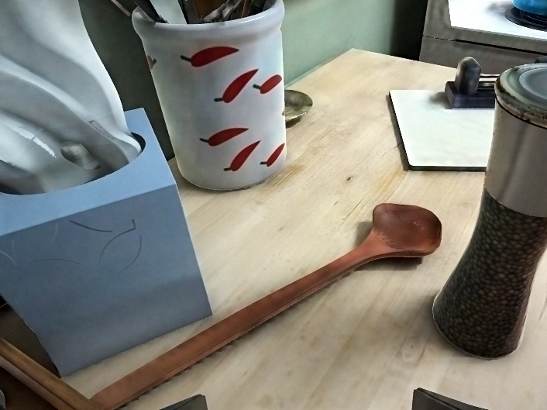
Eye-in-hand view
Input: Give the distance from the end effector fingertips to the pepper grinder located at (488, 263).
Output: 15.6 cm
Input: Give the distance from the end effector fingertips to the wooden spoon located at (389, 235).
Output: 23.6 cm
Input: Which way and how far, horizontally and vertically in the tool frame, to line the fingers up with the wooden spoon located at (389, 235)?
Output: right by 7.9 cm, then down by 5.4 cm
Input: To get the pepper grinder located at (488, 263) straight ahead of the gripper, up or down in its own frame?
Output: down
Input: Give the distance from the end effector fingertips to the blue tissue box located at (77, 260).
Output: 16.4 cm
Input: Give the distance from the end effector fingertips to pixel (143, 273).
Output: 15.9 cm
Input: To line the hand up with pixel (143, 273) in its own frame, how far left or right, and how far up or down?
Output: left by 10.5 cm, then down by 2.6 cm
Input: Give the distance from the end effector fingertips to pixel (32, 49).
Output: 22.7 cm
